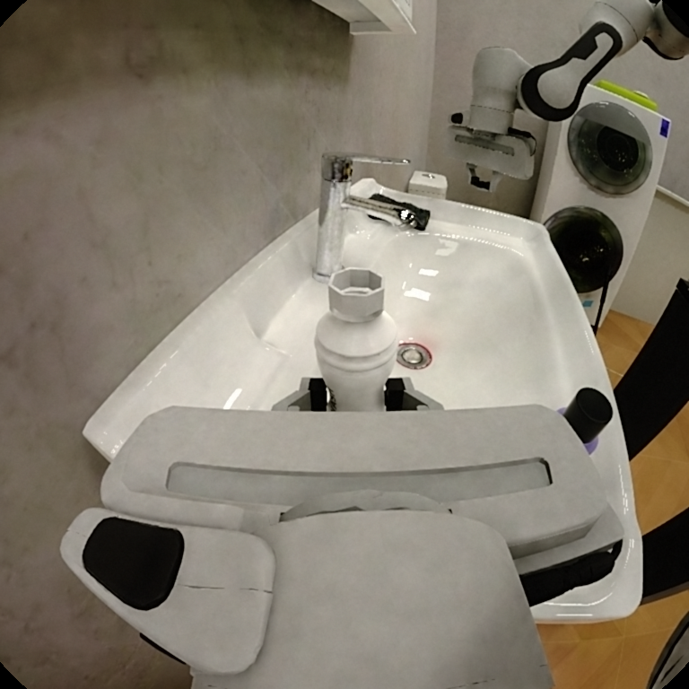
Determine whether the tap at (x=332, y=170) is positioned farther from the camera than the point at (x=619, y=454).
Yes.
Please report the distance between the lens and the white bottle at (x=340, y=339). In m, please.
Judging by eye, the white bottle at (x=340, y=339) is 0.139 m from the camera.
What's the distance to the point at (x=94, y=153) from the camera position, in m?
From the lens, the point at (x=94, y=153) is about 0.161 m away.
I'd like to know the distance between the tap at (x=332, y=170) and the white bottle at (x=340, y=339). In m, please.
The distance from the tap at (x=332, y=170) to the white bottle at (x=340, y=339) is 0.323 m.
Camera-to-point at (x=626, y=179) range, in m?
Looking through the camera, the point at (x=626, y=179) is about 1.016 m away.
